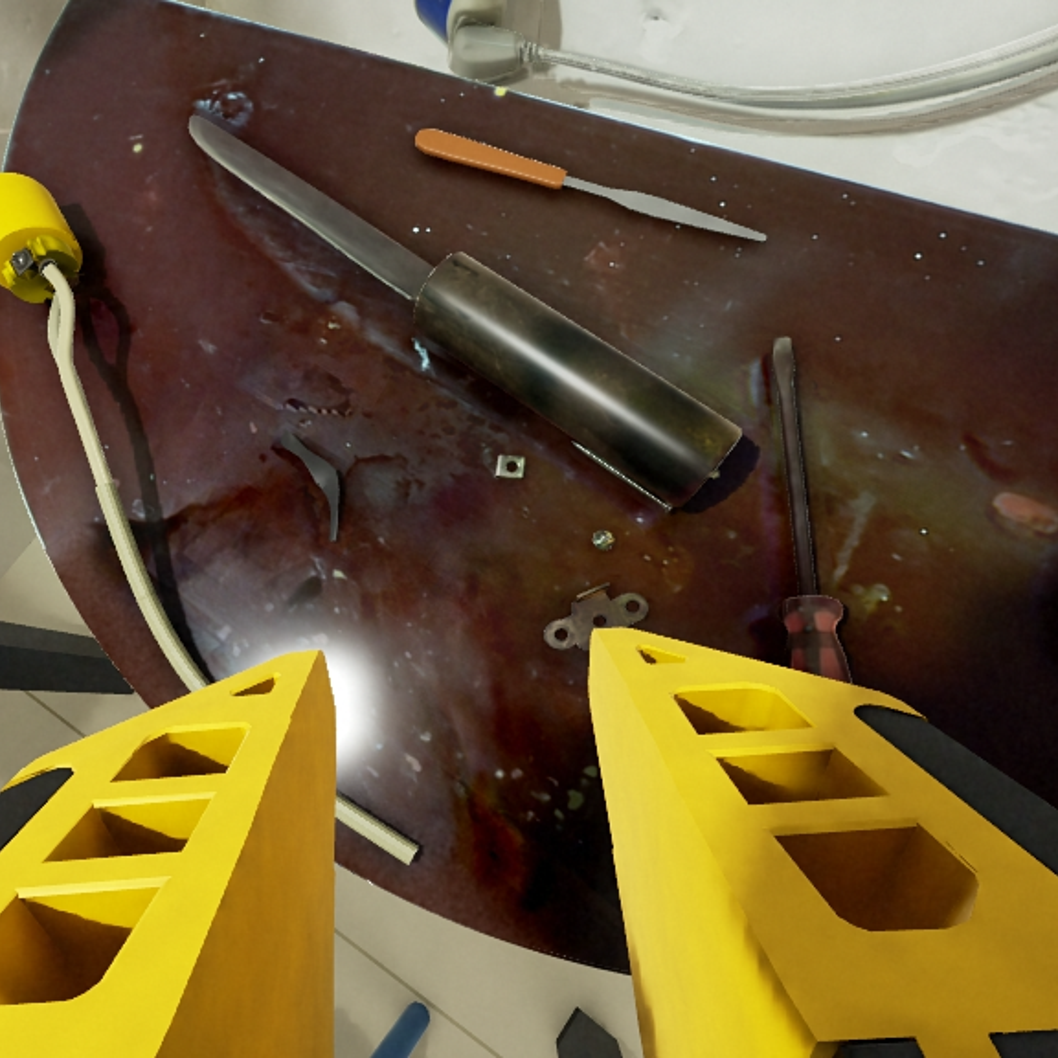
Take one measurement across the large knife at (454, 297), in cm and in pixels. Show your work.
Real size ≈ 2.9 cm
Edge pixels: (428, 339), (477, 261)
Size in pixels = sqrt((477 - 428)^2 + (339 - 261)^2) = 92 px
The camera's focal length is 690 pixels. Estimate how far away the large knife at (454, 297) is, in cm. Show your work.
Distance = focal length * real size / size in pixels = 690 * 2.9 / 92 = 21.8 cm
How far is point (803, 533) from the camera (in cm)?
20.9
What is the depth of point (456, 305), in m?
0.218
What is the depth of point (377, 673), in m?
0.220
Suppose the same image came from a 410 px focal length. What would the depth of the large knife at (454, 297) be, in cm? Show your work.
Distance = focal length * real size / size in pixels = 410 * 2.9 / 92 = 12.9 cm
